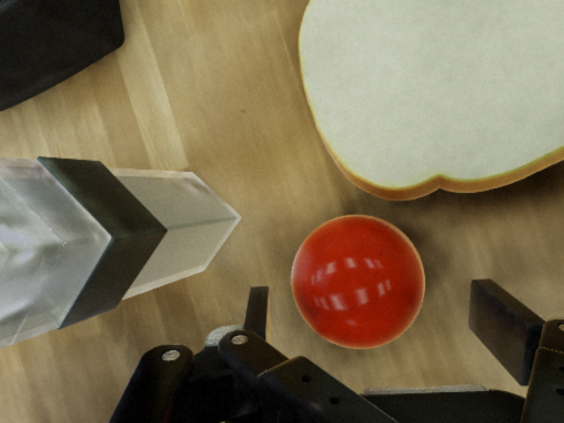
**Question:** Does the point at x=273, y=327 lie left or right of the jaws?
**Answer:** Left, judging by the image.

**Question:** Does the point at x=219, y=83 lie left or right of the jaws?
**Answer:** Left, judging by the image.

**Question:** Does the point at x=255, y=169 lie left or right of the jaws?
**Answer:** Left, judging by the image.

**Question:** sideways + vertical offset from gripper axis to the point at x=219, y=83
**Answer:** Go 7.1 cm to the left and 9.2 cm up.

